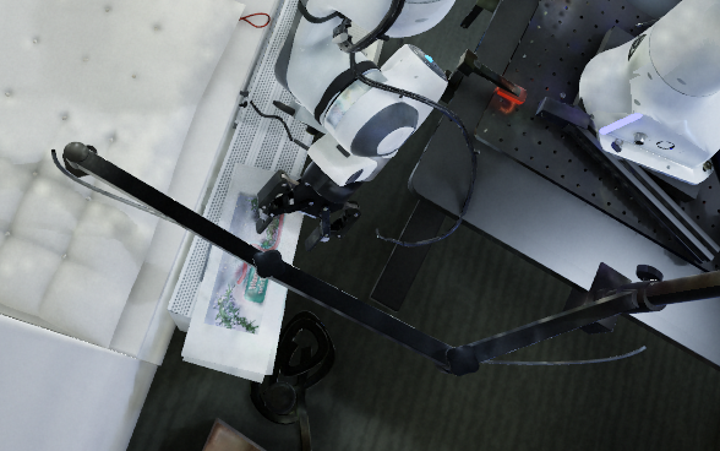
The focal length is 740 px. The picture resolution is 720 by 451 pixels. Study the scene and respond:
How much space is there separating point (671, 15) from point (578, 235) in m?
0.303

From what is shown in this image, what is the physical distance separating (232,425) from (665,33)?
45.45 inches

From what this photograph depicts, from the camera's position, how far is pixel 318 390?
63.93 inches

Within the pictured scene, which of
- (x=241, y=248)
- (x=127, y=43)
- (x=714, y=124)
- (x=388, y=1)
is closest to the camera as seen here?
(x=388, y=1)

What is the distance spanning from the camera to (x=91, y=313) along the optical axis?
31.49 inches

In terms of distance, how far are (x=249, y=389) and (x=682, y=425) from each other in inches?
41.18

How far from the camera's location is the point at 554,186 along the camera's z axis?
100.7 centimetres

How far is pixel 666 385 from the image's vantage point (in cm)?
179.8

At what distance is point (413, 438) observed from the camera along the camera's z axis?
5.399 ft

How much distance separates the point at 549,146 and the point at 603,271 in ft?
0.602

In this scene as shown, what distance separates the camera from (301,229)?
168.8 cm

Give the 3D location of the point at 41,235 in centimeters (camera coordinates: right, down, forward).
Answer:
(-34.8, 1.1, 79.9)

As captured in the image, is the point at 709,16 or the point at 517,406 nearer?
the point at 709,16

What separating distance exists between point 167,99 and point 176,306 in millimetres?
336

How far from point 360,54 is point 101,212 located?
0.351 m

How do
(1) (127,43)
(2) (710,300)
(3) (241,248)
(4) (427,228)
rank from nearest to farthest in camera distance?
(3) (241,248), (1) (127,43), (2) (710,300), (4) (427,228)

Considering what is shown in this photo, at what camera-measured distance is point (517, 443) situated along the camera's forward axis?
169.3 centimetres

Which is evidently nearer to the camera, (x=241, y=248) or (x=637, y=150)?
(x=241, y=248)

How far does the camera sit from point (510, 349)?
33.03 inches

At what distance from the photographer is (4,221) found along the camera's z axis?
31.59 inches

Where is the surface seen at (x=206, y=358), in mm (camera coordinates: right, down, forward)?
(-221, 191, 1059)

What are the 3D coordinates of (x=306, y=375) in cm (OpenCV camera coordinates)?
(-11.6, 32.7, 160.5)

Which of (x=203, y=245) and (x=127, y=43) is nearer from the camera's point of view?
(x=127, y=43)
